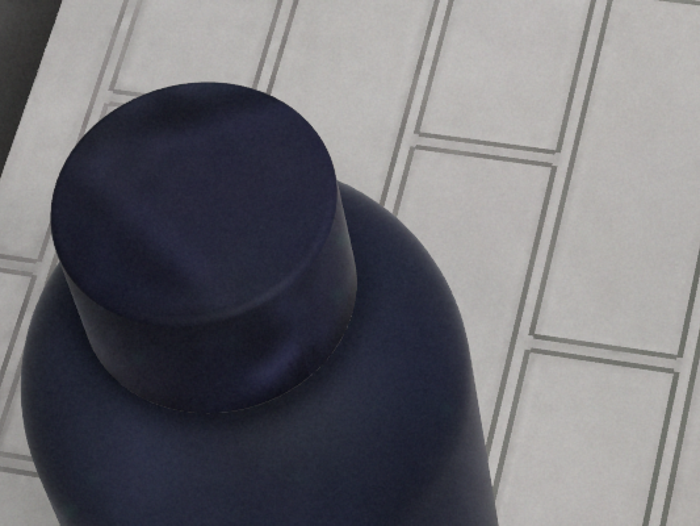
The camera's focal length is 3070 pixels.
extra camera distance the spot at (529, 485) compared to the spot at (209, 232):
0.22 m
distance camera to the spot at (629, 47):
0.72 m
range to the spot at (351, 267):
0.46 m
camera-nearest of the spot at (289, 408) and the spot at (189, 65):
the spot at (289, 408)
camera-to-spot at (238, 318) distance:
0.44 m
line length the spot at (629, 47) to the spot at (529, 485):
0.12 m
